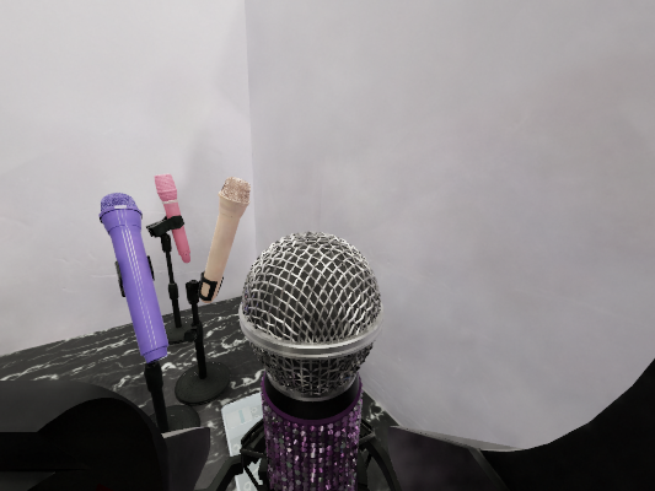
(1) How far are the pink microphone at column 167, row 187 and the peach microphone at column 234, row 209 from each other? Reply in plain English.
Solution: About 0.317 metres apart.
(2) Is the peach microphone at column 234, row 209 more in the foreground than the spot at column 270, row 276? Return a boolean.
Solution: False
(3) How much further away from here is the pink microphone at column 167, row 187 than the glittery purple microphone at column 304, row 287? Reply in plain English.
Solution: The gap is 0.499 metres.
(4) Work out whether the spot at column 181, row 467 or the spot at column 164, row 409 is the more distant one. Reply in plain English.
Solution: My answer is the spot at column 164, row 409.
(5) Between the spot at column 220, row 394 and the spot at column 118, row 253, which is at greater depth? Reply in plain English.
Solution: The spot at column 220, row 394, by depth.
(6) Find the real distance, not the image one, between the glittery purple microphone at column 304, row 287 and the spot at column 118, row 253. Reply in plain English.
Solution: About 0.348 metres, straight-line.
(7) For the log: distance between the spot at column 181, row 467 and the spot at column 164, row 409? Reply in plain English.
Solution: Around 0.413 metres.
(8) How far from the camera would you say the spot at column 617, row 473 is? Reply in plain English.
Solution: That's 0.038 metres.
